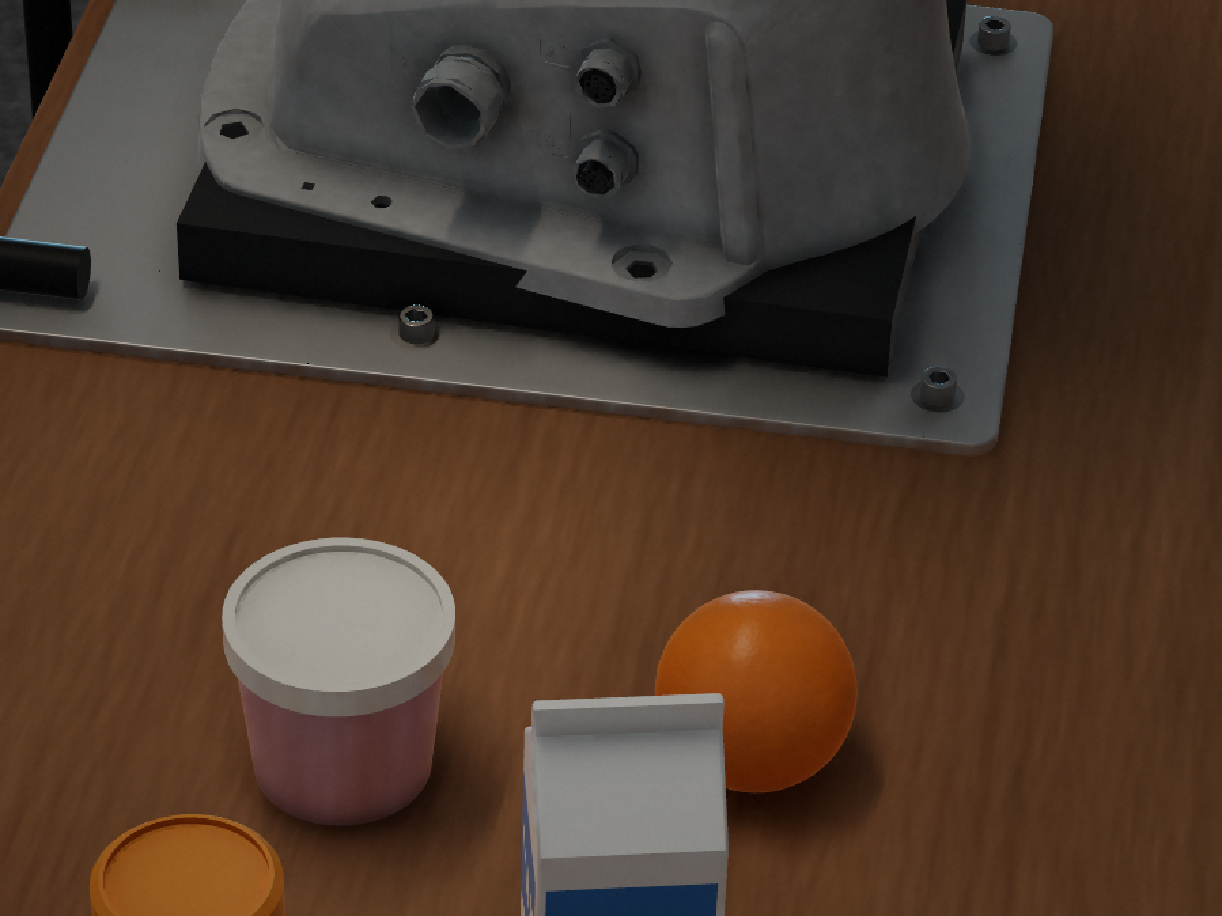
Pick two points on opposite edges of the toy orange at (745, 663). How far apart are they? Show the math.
Physical size ≈ 4.9 cm
Opposite edges: (702, 606), (824, 765)
Size in pixels = sqrt((824 - 702)^2 + (765 - 606)^2) = 200 px
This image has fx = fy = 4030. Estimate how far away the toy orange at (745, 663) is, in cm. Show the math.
Depth = focal length * physical size / size in pixels = 4030 * 4.9 / 200 = 98.7 cm
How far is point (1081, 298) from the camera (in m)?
1.162
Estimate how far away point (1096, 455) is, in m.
1.107
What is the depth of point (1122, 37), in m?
1.267
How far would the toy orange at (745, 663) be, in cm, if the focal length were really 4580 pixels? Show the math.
Depth = focal length * physical size / size in pixels = 4580 * 4.9 / 200 = 112.2 cm
